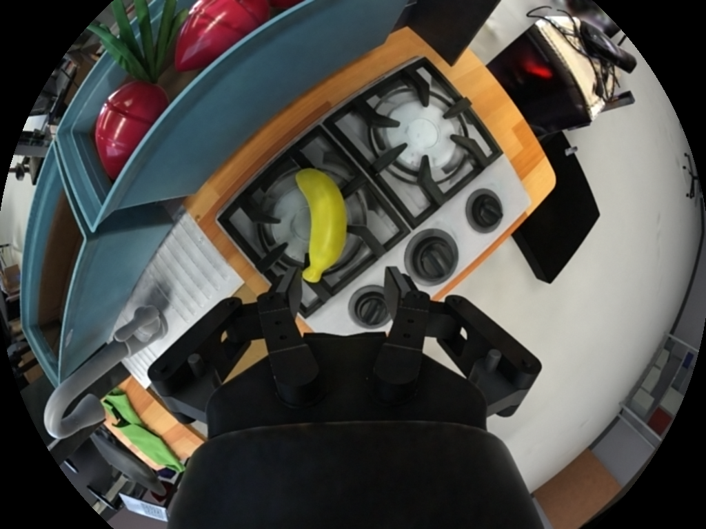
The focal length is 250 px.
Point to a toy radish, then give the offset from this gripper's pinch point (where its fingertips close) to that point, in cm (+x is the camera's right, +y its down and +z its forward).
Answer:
[134, 103], offset (-10.5, -9.4, -8.4)

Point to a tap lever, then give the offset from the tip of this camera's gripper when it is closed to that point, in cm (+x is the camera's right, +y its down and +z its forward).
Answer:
(149, 313), offset (-21.9, 4.3, 4.9)

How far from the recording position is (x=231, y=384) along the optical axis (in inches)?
2.40

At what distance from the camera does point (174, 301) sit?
0.26 m

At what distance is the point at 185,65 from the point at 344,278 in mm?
217

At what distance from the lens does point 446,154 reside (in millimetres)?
213

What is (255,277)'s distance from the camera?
0.25m

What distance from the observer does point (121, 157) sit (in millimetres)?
83

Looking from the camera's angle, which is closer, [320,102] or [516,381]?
[516,381]

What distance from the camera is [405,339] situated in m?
0.07

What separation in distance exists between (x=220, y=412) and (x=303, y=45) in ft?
0.59

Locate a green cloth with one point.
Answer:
(115, 409)

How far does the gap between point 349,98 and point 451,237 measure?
176mm

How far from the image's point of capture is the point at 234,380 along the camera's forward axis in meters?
0.06

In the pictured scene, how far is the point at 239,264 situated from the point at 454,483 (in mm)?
269

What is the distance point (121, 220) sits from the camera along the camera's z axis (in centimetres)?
11.9

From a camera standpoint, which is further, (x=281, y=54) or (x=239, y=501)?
(x=281, y=54)

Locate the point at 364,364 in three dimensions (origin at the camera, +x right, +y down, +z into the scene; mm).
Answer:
(4, 31, 73)

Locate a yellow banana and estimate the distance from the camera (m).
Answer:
[329,219], 0.179 m

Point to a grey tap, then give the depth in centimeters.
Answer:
[109, 355], 15.8 centimeters

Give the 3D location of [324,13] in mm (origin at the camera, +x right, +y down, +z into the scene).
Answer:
(-16, -137, 83)

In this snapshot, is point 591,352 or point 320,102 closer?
point 320,102

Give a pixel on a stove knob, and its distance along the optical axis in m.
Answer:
(371, 305), 0.235 m
